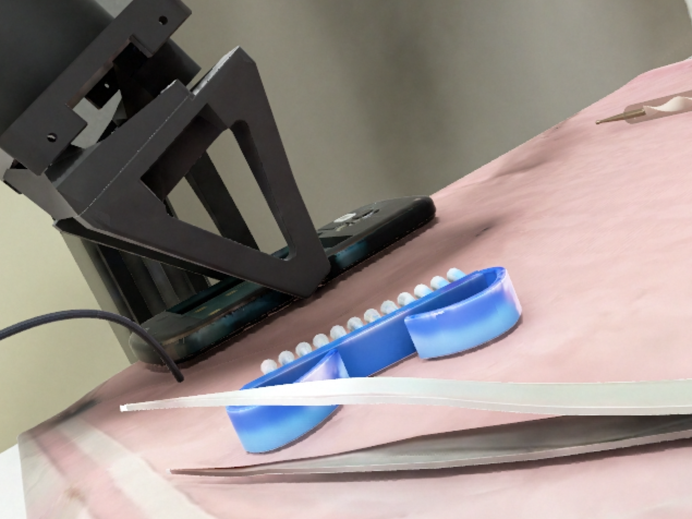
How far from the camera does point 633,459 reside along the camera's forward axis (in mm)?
96

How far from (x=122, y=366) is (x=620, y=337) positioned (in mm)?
2120

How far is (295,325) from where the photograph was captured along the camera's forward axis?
22.7cm

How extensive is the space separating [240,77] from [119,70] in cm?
5.0

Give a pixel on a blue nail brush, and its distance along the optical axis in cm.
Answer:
(492, 303), 14.9 cm

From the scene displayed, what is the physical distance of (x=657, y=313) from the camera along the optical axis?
0.13m

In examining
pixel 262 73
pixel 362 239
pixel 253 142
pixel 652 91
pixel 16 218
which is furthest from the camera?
pixel 16 218

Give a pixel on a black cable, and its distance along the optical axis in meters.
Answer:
(62,316), 0.190 meters

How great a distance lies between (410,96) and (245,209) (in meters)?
0.69

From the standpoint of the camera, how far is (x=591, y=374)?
4.79 inches

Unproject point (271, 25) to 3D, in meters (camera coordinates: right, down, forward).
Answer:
(-0.110, -0.348, 1.080)

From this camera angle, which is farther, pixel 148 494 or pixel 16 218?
pixel 16 218

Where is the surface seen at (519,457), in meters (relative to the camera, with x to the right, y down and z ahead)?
(0.025, 0.029, 0.104)

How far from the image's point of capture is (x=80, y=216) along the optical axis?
0.645 feet

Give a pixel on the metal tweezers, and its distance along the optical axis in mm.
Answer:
[630, 410], 92 mm

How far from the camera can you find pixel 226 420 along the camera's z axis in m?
0.17

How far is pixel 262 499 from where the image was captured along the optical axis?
125 millimetres

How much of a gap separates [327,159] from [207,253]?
3.043 feet

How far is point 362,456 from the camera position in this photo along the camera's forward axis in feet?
0.40

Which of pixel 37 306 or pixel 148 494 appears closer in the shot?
pixel 148 494
